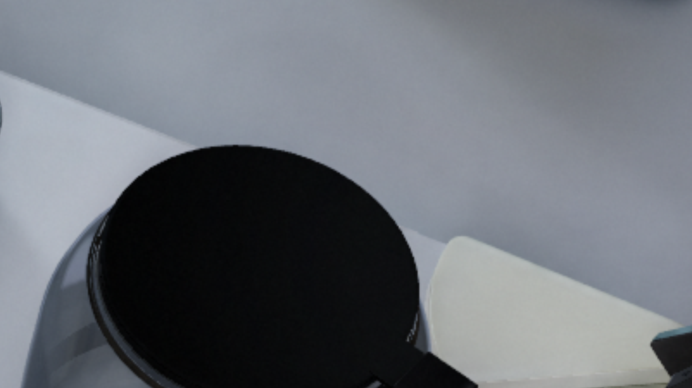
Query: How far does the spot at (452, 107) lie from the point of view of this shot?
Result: Around 2.39 meters.
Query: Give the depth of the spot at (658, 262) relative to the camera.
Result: That's 2.36 meters.
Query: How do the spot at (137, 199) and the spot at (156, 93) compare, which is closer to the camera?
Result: I'd say the spot at (137, 199).
